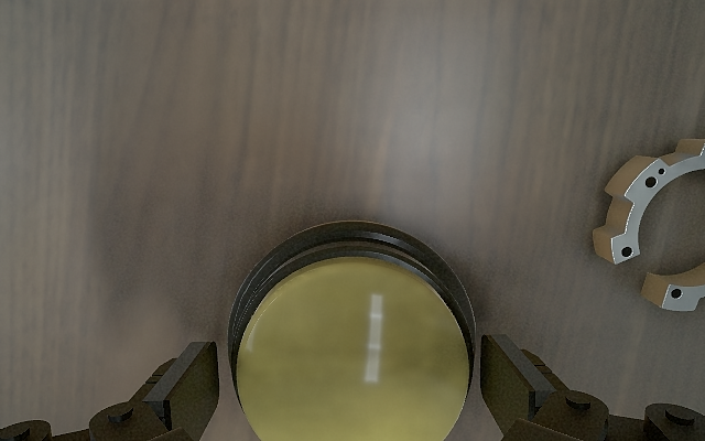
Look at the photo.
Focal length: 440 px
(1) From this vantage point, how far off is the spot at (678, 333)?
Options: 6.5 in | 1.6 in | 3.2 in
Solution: 6.5 in
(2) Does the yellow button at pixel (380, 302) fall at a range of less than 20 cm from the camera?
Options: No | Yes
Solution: Yes
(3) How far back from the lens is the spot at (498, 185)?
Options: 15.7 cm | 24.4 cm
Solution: 15.7 cm
